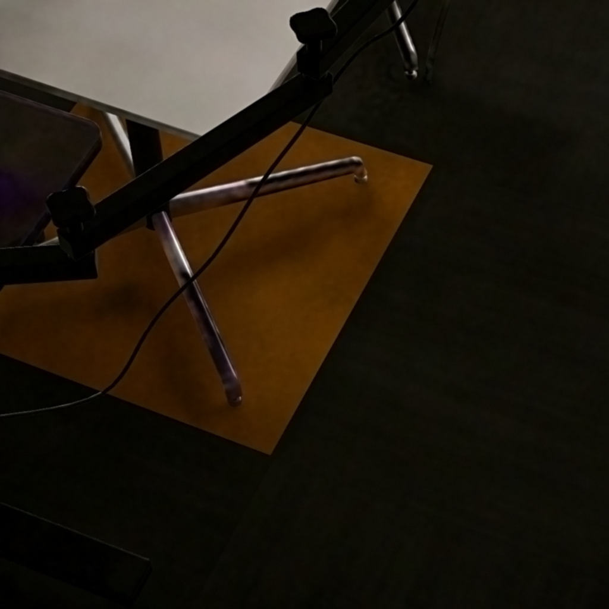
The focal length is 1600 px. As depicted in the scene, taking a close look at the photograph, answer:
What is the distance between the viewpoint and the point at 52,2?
1.79 meters

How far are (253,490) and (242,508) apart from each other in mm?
32

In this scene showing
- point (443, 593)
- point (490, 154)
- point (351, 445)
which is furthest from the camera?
point (490, 154)

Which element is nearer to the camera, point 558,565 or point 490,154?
point 558,565

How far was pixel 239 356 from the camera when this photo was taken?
7.821ft

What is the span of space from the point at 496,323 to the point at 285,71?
80.7cm

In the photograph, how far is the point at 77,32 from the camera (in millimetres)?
1763

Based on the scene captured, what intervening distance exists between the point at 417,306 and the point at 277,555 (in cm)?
47.3

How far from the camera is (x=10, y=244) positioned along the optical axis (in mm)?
1462

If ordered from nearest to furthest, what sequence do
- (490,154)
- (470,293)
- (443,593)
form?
(443,593)
(470,293)
(490,154)

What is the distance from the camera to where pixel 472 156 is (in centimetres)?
262.1

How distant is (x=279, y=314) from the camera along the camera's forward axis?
2.43 meters

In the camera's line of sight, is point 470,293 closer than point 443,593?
No

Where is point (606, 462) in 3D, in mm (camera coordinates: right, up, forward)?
(425, -222, 2248)

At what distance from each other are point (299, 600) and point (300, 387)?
13.67 inches

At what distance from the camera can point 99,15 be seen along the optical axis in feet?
5.84

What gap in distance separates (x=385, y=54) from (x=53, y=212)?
70.19 inches

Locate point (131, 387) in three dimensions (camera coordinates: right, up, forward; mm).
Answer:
(-255, -122, 2356)

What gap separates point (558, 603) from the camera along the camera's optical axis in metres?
2.12

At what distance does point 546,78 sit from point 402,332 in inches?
23.63

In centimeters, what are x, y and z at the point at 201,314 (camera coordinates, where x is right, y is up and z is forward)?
(-15.1, -1.5, 235.3)

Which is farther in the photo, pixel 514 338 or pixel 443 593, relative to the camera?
pixel 514 338

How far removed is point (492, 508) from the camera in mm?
2208
